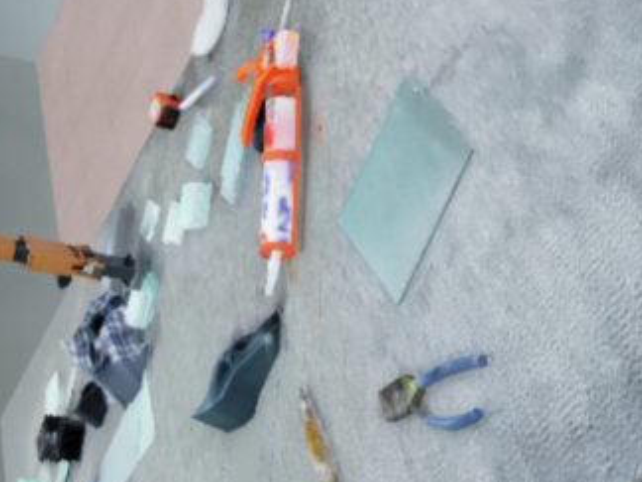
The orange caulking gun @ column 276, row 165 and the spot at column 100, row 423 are 0.78 metres apart.
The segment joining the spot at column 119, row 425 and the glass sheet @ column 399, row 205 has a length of 0.90 metres.
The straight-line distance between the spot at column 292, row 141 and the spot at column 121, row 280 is 0.61 metres.
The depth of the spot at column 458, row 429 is 1.45 metres.
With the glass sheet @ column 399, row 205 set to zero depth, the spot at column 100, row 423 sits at 0.76 metres.
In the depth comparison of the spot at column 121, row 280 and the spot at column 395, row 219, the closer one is the spot at column 395, row 219.
